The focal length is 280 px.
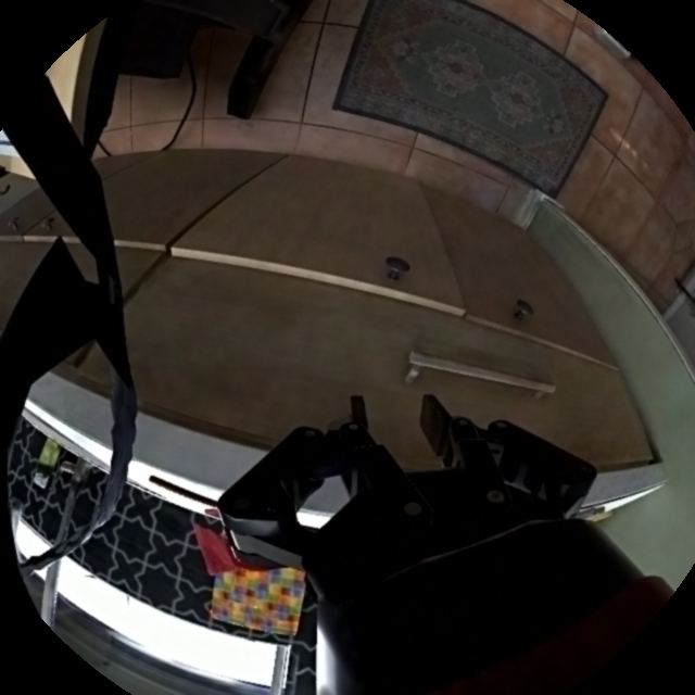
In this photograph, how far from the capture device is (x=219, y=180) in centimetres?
48.1

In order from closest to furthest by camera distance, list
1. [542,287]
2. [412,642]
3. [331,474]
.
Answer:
[412,642], [331,474], [542,287]

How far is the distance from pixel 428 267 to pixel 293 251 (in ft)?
0.630

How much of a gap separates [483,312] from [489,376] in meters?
0.146

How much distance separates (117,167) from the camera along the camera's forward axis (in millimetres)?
526

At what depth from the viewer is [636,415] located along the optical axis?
1.003ft

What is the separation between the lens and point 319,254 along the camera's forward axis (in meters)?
0.349

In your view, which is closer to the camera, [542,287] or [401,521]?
[401,521]

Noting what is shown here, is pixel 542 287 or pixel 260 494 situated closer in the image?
pixel 260 494

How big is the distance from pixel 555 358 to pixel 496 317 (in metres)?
0.118

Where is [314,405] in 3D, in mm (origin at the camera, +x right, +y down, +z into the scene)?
(-27, 47, 222)

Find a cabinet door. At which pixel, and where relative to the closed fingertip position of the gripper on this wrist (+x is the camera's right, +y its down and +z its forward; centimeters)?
(390, 212), offset (5.7, -30.2, 33.5)

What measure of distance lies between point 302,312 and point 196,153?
2.547 feet

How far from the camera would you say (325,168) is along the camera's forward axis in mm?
638

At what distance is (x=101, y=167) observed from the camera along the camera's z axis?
1.754 feet

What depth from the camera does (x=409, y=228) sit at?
1.539 ft

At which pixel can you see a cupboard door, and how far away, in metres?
[512, 276], 0.464 metres

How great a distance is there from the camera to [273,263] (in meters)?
0.319

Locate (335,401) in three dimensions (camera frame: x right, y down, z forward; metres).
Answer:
(-0.010, 0.044, 0.228)
